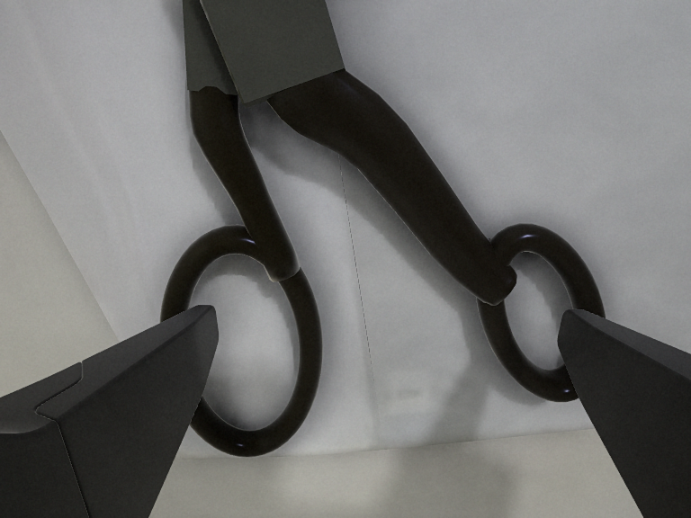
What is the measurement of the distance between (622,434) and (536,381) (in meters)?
0.045

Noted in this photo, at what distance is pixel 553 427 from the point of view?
0.151 m

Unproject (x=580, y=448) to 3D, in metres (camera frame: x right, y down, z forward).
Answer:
(0.087, 0.070, 0.161)

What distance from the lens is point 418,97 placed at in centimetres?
10.8

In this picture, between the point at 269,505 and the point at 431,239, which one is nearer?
the point at 431,239

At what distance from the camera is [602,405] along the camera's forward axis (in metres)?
0.090

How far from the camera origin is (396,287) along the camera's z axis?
0.130 meters

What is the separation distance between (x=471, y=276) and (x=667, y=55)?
2.73 inches

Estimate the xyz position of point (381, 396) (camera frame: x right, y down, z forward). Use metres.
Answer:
(0.012, 0.046, 0.147)

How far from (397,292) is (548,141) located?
0.058m

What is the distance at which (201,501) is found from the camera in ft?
0.583

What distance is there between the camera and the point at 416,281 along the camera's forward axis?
129 millimetres

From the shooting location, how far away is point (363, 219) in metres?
0.122

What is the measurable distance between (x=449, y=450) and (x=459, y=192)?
10.1 cm

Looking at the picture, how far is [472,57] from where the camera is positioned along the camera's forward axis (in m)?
0.104

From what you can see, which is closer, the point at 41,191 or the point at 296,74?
the point at 296,74

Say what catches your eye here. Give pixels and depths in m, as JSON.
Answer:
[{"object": "black large scissors", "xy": [303, 83], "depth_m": 0.094}]

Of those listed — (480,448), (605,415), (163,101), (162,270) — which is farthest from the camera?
(480,448)
